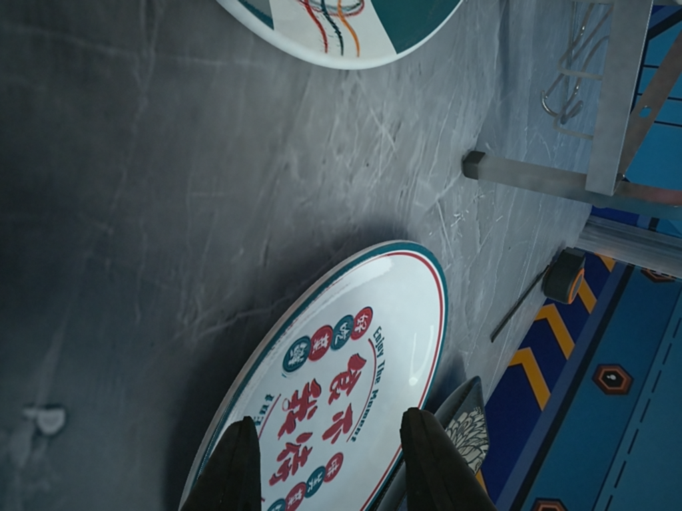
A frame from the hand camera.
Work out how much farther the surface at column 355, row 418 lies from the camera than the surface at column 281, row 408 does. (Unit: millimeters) About 67 mm
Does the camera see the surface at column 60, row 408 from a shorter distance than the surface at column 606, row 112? Yes
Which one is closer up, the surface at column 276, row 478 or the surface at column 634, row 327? The surface at column 276, row 478
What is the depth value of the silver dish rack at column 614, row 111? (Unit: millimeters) About 222 mm
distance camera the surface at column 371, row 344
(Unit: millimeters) About 279 mm
